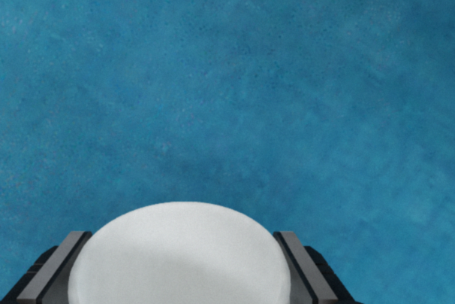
fingertips to the surface at (x=225, y=296) along approach axis (millimetres): 14
the surface at (x=132, y=224) sideways distance from gripper (millimetres): 22 to the left
claw alignment to the surface at (x=225, y=296) (millimetres): 18 to the right; 29 down
the surface at (x=132, y=224) vertical displacement from TCP boresight, wrist camera (millimetres): 6 up
